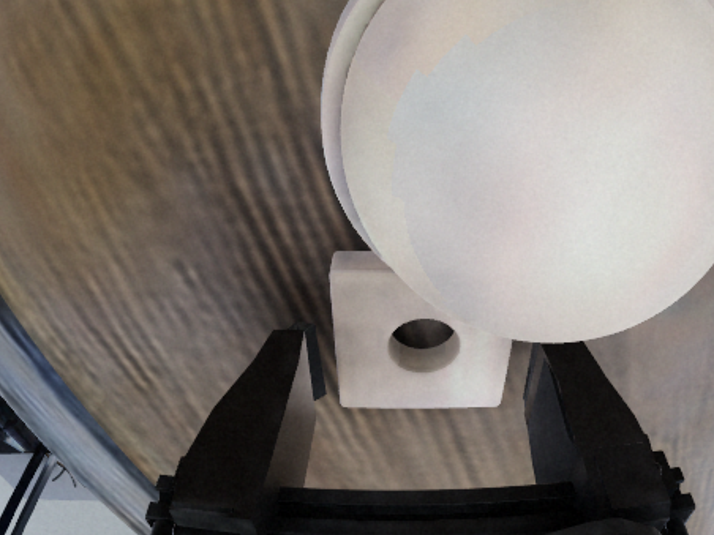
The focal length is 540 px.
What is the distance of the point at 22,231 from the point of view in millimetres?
131

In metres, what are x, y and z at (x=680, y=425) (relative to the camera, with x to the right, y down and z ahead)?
(0.108, 0.056, 0.157)

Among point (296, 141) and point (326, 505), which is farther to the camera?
point (296, 141)

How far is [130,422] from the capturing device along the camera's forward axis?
171 millimetres

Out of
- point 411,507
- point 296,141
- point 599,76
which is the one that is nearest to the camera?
point 599,76

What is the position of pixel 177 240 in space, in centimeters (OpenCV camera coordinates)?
(-4.4, -0.6, 12.9)

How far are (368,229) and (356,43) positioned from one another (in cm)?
1.7

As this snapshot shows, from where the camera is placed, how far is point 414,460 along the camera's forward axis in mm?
169

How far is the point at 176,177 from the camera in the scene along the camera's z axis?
0.12 metres

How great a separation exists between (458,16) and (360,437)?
0.15m

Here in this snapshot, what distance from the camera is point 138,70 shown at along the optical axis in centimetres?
10.5

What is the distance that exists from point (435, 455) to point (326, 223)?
8.9 cm

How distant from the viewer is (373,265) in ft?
0.39

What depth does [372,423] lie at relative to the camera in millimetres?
160

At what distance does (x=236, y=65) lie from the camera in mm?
104

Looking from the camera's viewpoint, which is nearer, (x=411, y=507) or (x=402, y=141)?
(x=402, y=141)

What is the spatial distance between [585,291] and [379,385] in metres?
0.10
